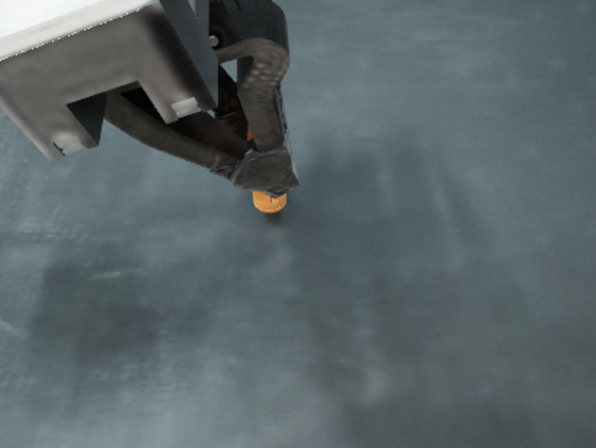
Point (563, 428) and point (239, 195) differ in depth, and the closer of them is point (563, 428).
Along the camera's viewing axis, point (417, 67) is 31.8 cm out.
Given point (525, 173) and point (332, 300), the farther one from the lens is point (525, 173).
